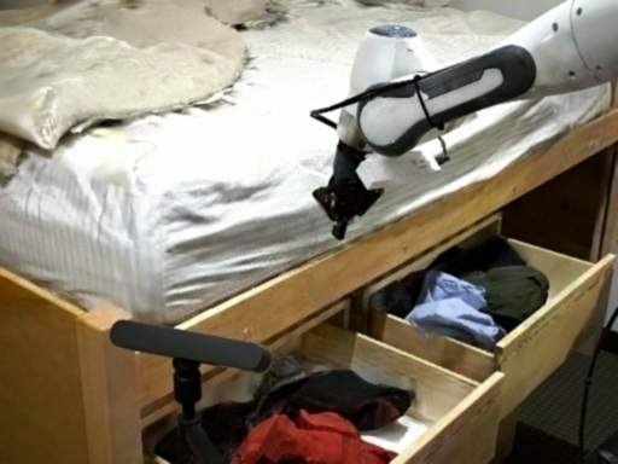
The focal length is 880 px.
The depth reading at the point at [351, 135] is 130 cm.
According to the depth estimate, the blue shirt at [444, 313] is 193 cm from the camera.
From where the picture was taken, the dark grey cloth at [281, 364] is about 189 cm away.
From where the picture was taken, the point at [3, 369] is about 159 cm away.
